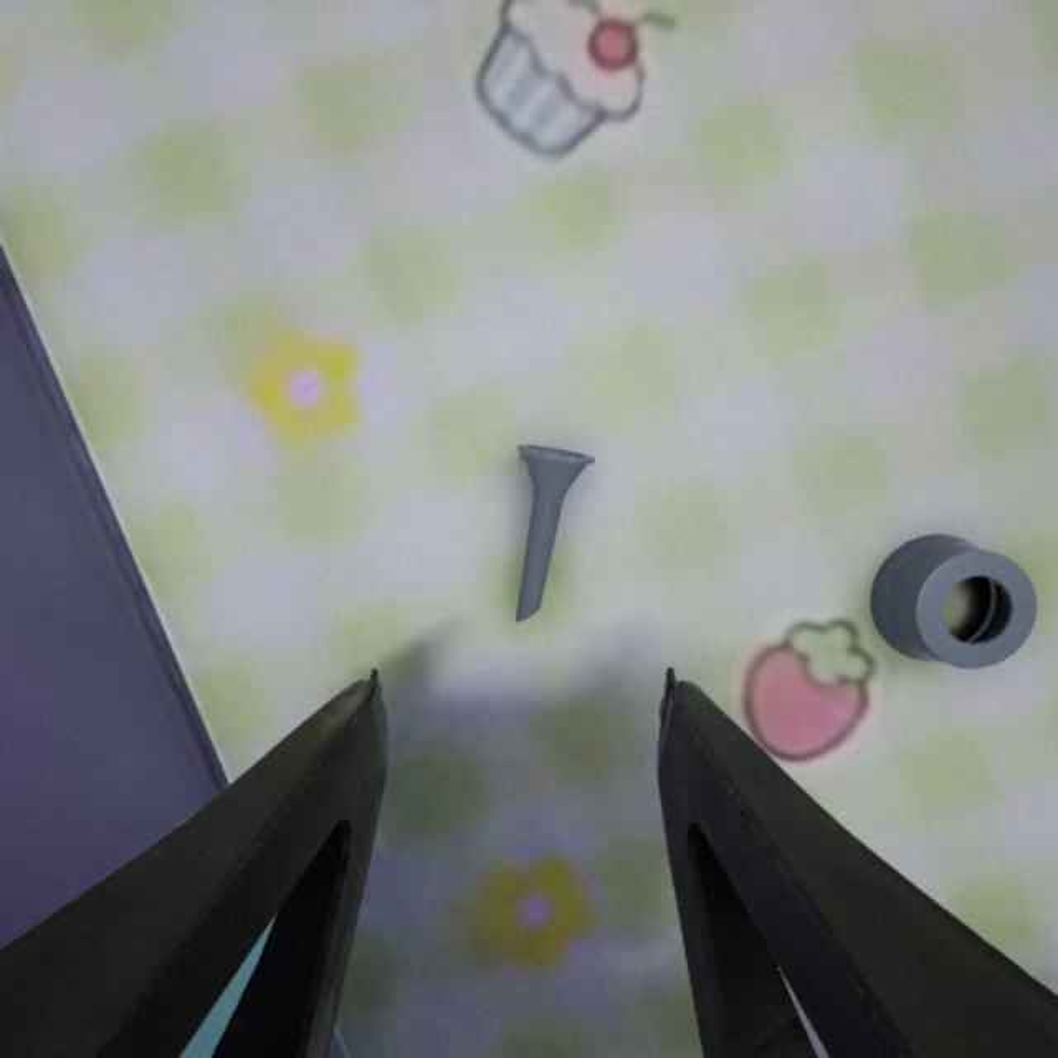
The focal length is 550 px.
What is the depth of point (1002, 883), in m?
0.162
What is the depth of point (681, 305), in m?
0.150
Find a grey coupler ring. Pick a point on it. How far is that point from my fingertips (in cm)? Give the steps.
Where the fingertips would meet: at (521, 709), depth ≈ 8.7 cm
Grey coupler ring: at (923, 589), depth ≈ 14.0 cm
Ahead = object depth - fingertip depth = 14.0 - 8.7 = 5.3 cm
Right of the fingertips ≈ 10.1 cm
Down from the fingertips ≈ -1.3 cm
Distance = √(ahead² + right² + down²) = √(5.3² + 10.1² + (-1.3)²) = 11.5 cm
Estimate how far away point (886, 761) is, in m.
0.159
